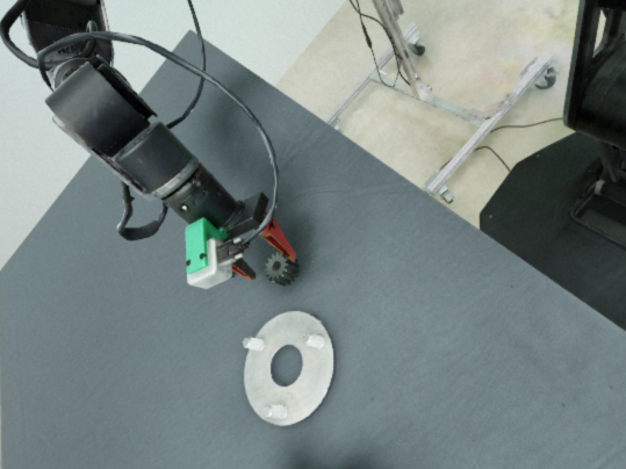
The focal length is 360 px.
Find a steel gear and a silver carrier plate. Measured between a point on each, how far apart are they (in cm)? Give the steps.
Steel gear: at (279, 268), depth ≈ 47.5 cm
Silver carrier plate: at (266, 385), depth ≈ 44.5 cm
Offset in the image plane ≈ 14.7 cm
Depth offset = 47.5 - 44.5 = 3.0 cm
Distance = √(offset in the image plane² + depth offset²) = √(14.7² + 3.0²) = 15.0 cm
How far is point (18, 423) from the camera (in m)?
0.711
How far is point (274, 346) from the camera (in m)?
0.459
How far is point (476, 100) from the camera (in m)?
1.530
